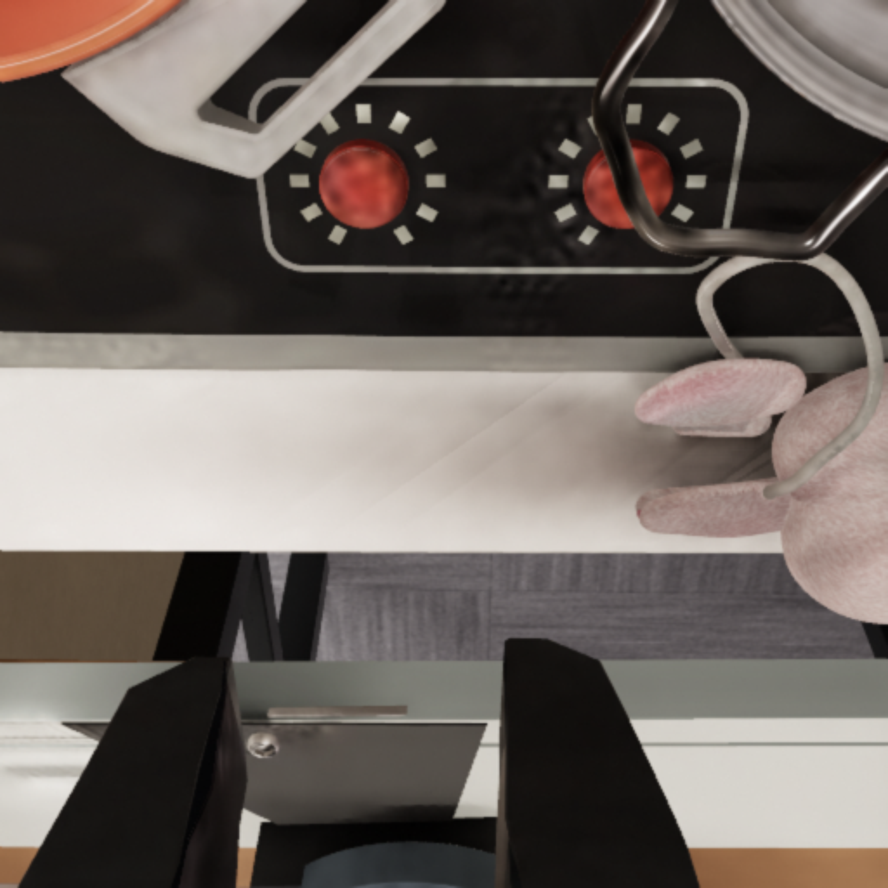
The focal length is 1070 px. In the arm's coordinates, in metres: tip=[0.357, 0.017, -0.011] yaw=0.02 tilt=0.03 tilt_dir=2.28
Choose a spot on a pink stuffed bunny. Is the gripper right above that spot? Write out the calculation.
Pink stuffed bunny: pixel (845, 439)
Going straight down, the gripper lands at: (396, 410)
Gap right in the image ≈ 0.067 m
Gap up in the image ≈ 0.010 m (measured in the arm's xy plane; from this camera angle, the point appears below the landing spot)
Image right, in the arm's axes = (cos(yaw), sin(yaw)) = (cos(0.02), sin(0.02)) = (1.000, 0.020)
Image up, in the arm's axes = (-sin(yaw), cos(yaw)) = (-0.020, 1.000)
Move = gap right * image right + gap up * image up = 0.067 * (1.000, 0.020) + 0.010 * (-0.020, 1.000) = (0.067, 0.011) m
New position = tip + move = (0.357, 0.017) + (0.067, 0.011) = (0.424, 0.028) m
Distance to move = sqrt(0.067^2 + 0.011^2) = 0.068 m
Lined up (within 0.02 m)? 0.068 >= 0.02, so no
